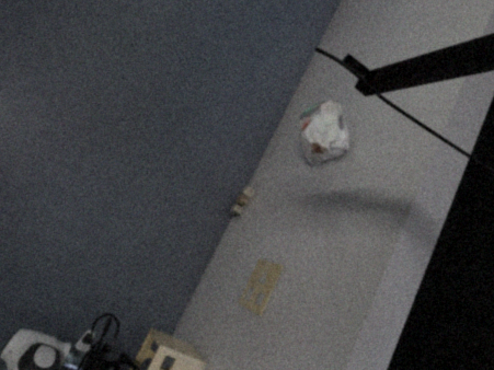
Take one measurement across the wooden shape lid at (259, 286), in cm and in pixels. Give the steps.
Actual size ~ 13.1 cm
Edge pixels: (249, 309), (271, 262)
Size in pixels = sqrt((271 - 249)**2 + (309 - 262)**2) = 52 px
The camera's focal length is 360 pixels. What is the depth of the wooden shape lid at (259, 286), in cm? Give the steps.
Depth = focal length * actual size / size in pixels = 360 * 13.1 / 52 = 90.7 cm
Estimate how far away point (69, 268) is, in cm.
113.2
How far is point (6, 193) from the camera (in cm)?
106.3
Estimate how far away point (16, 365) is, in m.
0.763
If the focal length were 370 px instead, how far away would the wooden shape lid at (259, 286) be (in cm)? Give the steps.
Depth = focal length * actual size / size in pixels = 370 * 13.1 / 52 = 93.2 cm
